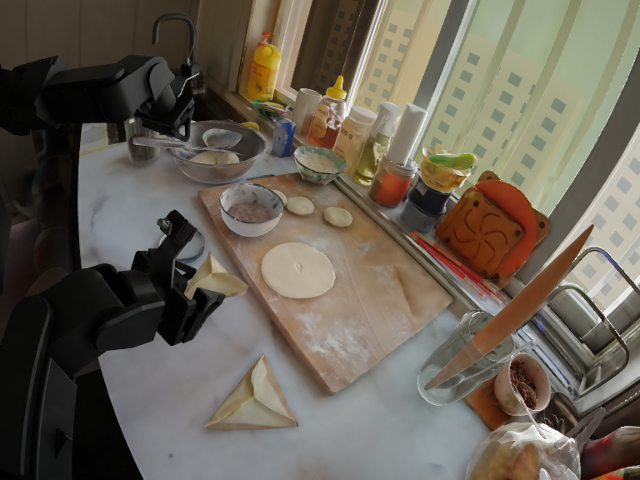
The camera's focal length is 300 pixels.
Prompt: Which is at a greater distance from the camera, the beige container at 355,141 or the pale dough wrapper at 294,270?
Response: the beige container

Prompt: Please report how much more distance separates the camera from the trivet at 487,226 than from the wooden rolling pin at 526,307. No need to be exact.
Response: ~25 cm

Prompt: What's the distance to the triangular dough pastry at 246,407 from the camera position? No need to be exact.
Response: ~31 cm

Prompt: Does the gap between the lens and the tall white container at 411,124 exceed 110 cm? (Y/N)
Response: N

